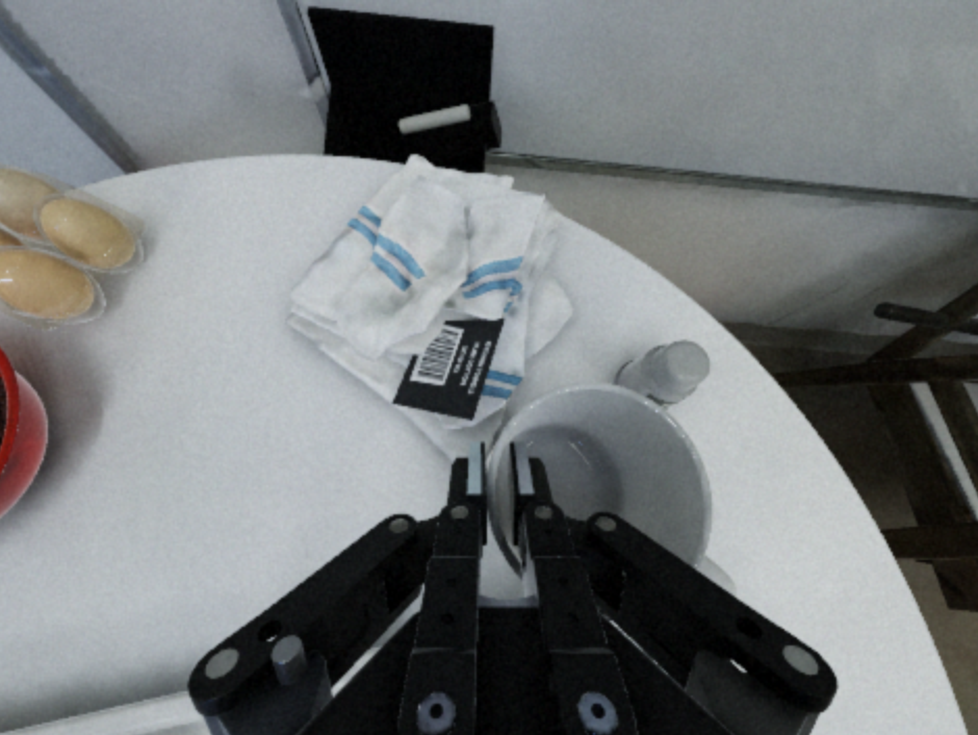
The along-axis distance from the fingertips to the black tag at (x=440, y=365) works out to 10.0 cm.
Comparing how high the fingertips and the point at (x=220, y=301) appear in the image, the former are lower.
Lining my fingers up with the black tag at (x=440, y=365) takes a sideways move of 3.4 cm left.
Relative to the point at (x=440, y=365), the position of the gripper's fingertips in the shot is lower.
